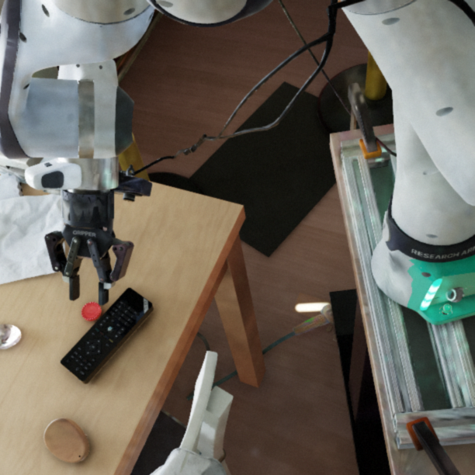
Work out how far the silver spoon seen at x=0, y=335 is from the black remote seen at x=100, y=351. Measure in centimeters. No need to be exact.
19
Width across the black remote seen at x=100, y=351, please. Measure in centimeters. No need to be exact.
6
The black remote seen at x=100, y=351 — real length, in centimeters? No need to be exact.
16
